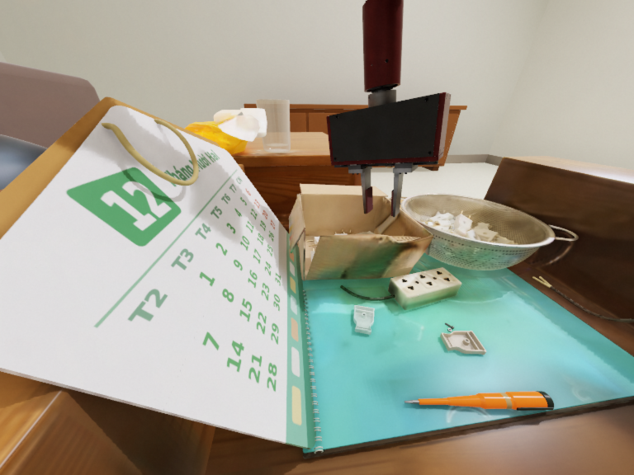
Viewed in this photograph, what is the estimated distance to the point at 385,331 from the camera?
0.278 metres

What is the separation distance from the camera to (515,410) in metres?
0.203

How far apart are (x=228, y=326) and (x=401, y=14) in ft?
1.212

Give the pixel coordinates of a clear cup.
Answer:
[280,139]

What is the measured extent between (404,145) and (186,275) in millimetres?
286

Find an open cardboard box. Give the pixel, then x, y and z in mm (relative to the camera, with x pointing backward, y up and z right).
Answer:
(347, 260), at (-328, -36, 47)

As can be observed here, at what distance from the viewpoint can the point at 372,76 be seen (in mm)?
262

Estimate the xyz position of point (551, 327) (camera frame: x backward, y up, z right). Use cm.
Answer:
(-28.3, -12.3, 31.7)

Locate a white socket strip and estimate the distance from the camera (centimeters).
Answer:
(420, 294), 29.9 centimeters

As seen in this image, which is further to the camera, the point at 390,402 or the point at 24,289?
the point at 390,402

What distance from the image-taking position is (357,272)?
1.148ft

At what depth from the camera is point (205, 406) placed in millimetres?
113

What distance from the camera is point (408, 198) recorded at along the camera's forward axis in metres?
0.484

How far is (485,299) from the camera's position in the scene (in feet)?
1.069

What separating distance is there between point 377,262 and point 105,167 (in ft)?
1.030

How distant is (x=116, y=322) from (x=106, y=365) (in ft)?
0.058

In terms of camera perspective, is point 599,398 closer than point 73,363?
No

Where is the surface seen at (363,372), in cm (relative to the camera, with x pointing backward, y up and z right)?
(-23.3, -15.1, 5.2)

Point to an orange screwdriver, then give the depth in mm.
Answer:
[508,402], 199 mm

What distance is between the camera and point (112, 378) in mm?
86

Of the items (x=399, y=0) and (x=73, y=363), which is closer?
(x=73, y=363)

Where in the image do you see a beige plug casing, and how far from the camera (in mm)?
[456,340], 264 mm
